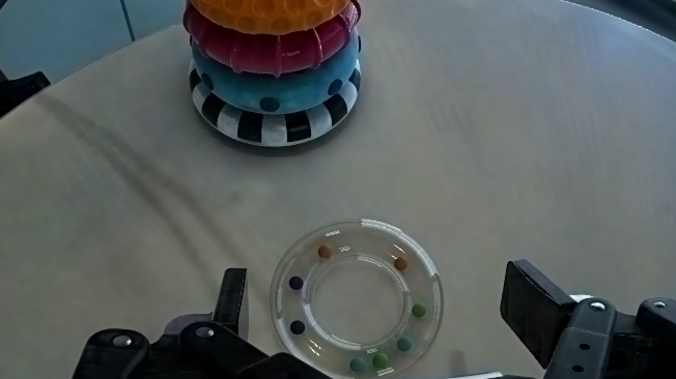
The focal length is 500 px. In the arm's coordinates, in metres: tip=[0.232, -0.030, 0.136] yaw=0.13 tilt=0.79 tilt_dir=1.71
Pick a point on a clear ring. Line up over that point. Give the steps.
Clear ring: pixel (371, 365)
Spot straight below the gripper: (349, 329)
Offset right in the picture ≈ 0.006 m
Offset up in the picture ≈ -0.023 m
Picture right, in the arm's axes = (cos(yaw), sin(yaw)) = (cos(0.13), sin(0.13)) = (0.992, 0.130)
Picture up, in the arm's axes = (-sin(yaw), cos(yaw)) = (-0.130, 0.992)
Move = offset right × picture right + offset up × picture up = 0.006 × (0.992, 0.130) + (-0.023) × (-0.130, 0.992) = (0.009, -0.022) m
Goal = tip + move = (0.232, -0.030) + (0.009, -0.022) = (0.241, -0.052) m
Distance to move = √(0.009² + (-0.022)²) = 0.024 m
Lined up before the move (within 0.02 m)? 0.024 ≥ 0.02, so no
